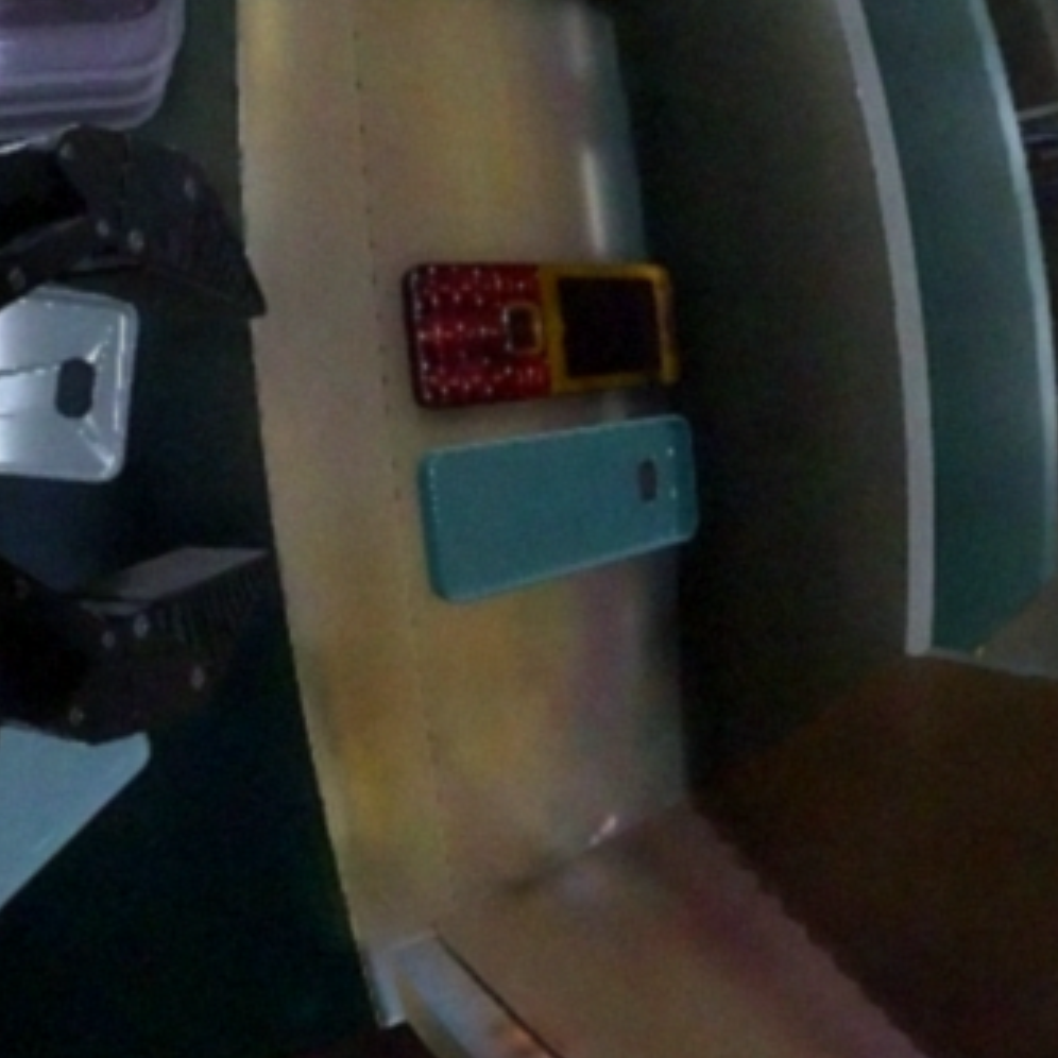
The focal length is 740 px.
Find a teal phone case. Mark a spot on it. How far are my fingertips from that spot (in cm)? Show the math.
Where the fingertips would meet: at (231, 434), depth ≈ 20.4 cm
Teal phone case: at (482, 536), depth ≈ 29.3 cm
Ahead = object depth − fingertip depth = 29.3 − 20.4 = 8.9 cm
Right of the fingertips ≈ 7.2 cm
Down from the fingertips ≈ 4.1 cm
Distance = √(ahead² + right² + down²) = √(8.9² + 7.2² + 4.1²) = 12.2 cm
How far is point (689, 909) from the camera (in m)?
0.265
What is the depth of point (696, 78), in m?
0.367
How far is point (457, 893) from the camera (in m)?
0.288
